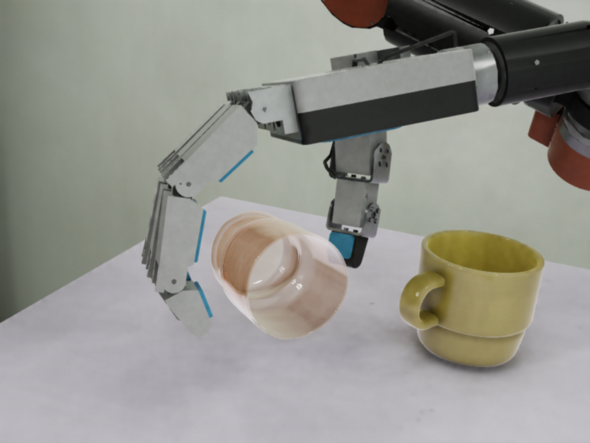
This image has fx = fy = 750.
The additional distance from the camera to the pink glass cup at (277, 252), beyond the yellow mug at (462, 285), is five inches.
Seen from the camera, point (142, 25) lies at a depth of forty-eight inches.
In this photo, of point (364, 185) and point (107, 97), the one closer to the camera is point (364, 185).
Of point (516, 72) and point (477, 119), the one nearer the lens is point (516, 72).
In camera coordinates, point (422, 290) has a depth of nineteen inches.
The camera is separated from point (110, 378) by eighteen inches.
